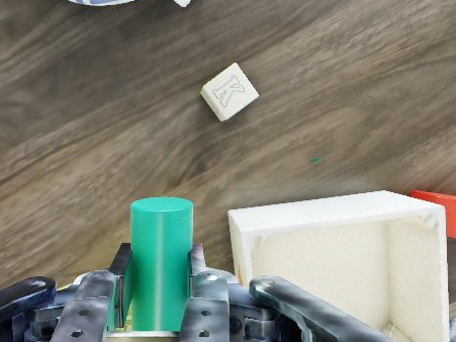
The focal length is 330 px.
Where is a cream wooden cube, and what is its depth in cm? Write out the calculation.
Position in the image: (228, 101)
Opposite edges: (210, 106), (247, 79)
Size in pixels = √((247 − 210)² + (106 − 79)²) = 46 px
Physical size ≈ 3.5 cm
Depth = focal length × physical size ÷ size in pixels = 330 × 3.5 ÷ 46 = 25.1 cm
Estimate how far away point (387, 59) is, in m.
0.262
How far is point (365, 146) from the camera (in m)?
0.270
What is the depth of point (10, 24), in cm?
25.8
